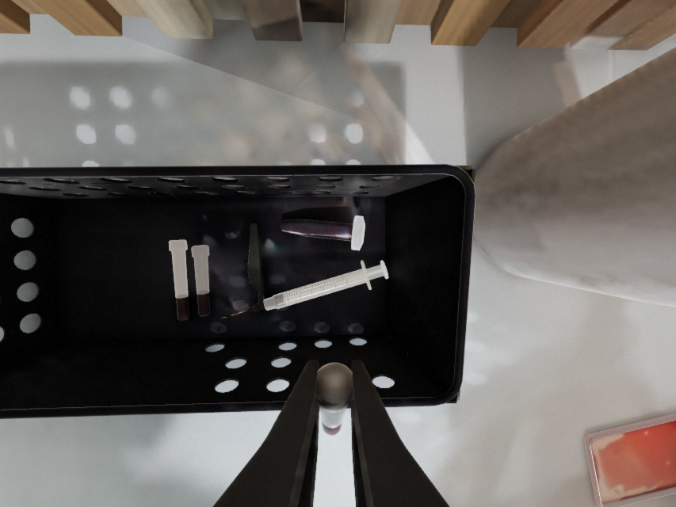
Prompt: Looking at this photo, what's the depth of the clear syringe @ (x=254, y=271)?
Response: 0.213 metres

Prompt: Estimate the extra distance from the camera to the surface at (x=248, y=276) compared with the surface at (x=254, y=188).
Response: 0.040 metres

Prompt: Given 0.14 metres, is the sample tube @ (x=331, y=391) nearer the camera than that?
Response: yes

Prompt: Give me the direct distance from the clear syringe @ (x=254, y=271) to the sample tube @ (x=331, y=391).
Response: 0.147 metres

Prompt: State how much farther from the camera the surface at (x=126, y=276) is than the surface at (x=28, y=394).
Response: 0.055 metres

